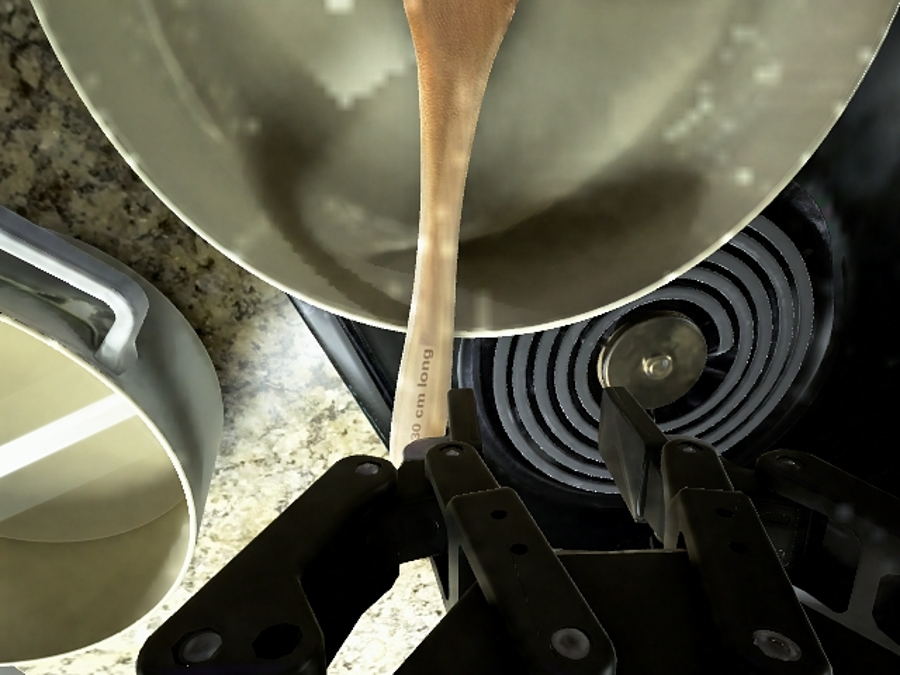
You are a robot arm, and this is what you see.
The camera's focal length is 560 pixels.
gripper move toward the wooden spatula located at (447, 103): Left by 2.6 cm, then up by 9.5 cm, then forward by 7.3 cm.
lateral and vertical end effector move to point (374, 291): Left by 5.7 cm, then up by 2.1 cm.
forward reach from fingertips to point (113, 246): 17.4 cm.
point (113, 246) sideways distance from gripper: Left by 21.7 cm.
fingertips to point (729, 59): 18.7 cm.
